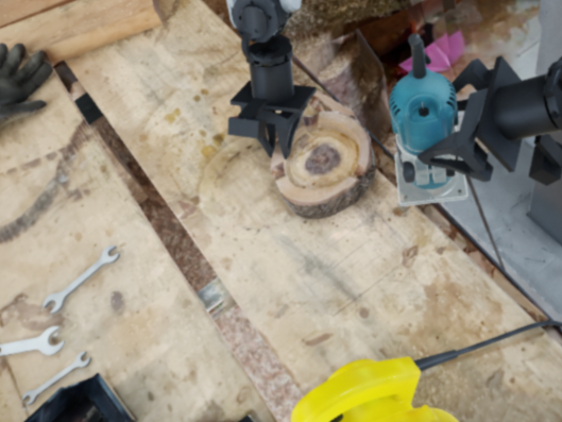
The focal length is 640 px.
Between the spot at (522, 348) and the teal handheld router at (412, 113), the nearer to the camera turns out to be the teal handheld router at (412, 113).
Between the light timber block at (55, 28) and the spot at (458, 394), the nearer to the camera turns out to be the spot at (458, 394).
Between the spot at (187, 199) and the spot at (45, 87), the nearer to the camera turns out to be the spot at (187, 199).
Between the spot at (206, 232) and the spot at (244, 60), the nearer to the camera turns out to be the spot at (206, 232).
